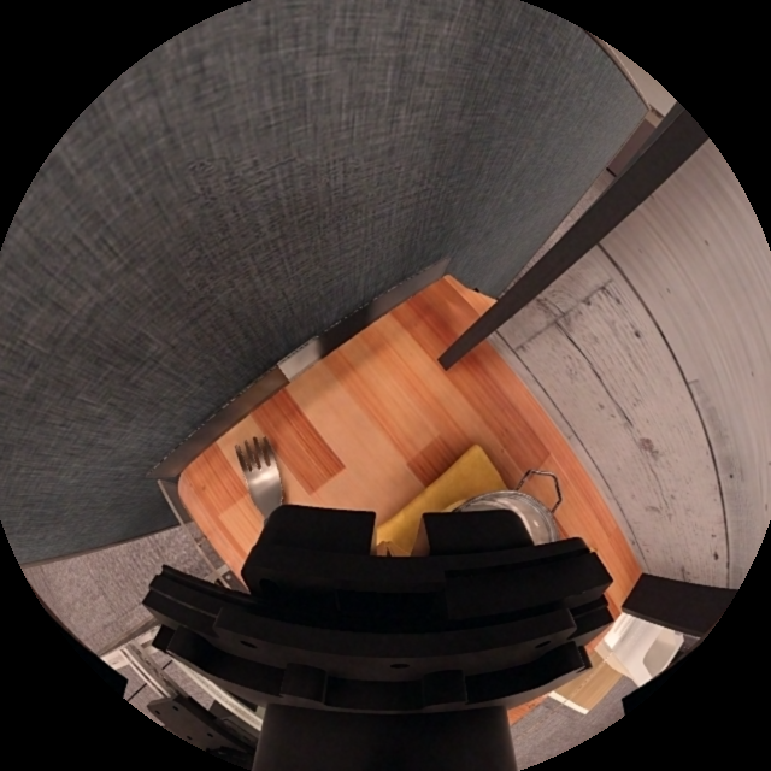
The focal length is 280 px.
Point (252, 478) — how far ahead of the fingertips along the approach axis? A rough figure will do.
1 in
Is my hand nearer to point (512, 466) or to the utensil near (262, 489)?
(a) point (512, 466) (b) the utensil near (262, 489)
(b)
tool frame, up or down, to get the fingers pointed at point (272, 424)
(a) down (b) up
(b)
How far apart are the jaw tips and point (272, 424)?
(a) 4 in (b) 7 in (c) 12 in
(a)
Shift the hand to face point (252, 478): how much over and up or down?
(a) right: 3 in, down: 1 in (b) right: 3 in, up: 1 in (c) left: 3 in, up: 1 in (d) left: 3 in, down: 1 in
(c)
